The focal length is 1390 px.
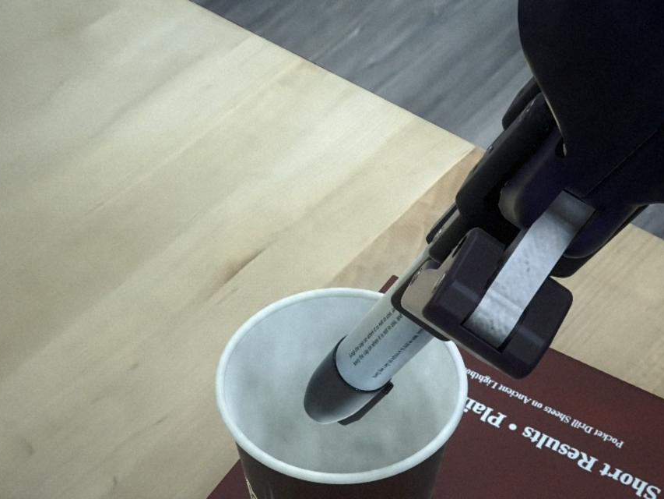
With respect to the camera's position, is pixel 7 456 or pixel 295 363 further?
pixel 7 456

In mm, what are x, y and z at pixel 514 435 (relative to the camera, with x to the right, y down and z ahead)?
(81, 82, 611)

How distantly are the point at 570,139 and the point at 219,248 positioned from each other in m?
0.473

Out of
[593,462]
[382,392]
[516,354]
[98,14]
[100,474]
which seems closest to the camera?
[516,354]

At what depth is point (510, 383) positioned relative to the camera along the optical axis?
631mm

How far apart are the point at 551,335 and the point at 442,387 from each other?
0.726 ft

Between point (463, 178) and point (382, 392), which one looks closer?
point (382, 392)

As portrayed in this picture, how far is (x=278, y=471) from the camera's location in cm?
47.0

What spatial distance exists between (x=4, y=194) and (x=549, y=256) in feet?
1.718

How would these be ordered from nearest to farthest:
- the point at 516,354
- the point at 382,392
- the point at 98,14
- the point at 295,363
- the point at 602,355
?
1. the point at 516,354
2. the point at 382,392
3. the point at 295,363
4. the point at 602,355
5. the point at 98,14

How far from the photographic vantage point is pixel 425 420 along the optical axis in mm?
540

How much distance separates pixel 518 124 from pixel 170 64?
560 mm

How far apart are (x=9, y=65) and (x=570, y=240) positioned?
2.009 ft

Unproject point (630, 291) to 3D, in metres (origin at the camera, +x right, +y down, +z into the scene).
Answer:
(0.156, 0.022, 0.723)

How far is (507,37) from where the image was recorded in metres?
2.305

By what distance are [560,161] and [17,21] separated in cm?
65.2

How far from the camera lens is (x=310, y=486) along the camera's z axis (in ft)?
1.561

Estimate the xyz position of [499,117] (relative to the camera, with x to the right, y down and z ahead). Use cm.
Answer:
(26.1, -20.6, 216.4)

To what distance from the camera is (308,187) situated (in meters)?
0.776

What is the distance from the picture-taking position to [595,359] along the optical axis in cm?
69.1

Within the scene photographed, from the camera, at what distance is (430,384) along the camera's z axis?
529 millimetres

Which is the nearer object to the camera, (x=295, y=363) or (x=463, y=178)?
(x=295, y=363)

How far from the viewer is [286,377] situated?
54.4 centimetres
